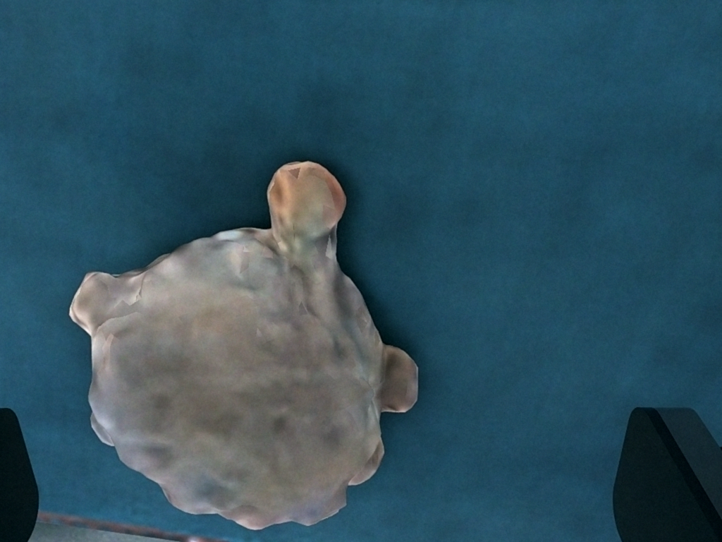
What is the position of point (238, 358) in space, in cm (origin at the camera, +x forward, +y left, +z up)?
(12.9, 2.3, -1.6)

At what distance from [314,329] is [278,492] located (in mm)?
33

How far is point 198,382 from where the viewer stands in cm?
12.8

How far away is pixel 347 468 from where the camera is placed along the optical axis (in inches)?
5.80

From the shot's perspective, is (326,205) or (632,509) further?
(326,205)

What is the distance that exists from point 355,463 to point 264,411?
0.028 m

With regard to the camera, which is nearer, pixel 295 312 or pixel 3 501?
pixel 3 501

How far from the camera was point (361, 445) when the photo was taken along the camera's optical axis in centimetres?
15.0

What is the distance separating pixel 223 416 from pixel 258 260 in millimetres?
32

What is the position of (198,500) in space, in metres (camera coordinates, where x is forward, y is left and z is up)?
(0.140, 0.033, -0.046)

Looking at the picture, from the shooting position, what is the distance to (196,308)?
13.1cm

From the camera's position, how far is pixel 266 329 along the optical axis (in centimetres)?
13.3

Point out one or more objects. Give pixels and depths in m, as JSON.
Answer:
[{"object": "lumpy grey brown toy", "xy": [212, 322], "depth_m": 0.129}]

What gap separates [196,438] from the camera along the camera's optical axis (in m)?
0.131

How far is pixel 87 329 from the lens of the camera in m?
0.137

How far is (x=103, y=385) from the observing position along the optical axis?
0.430 ft
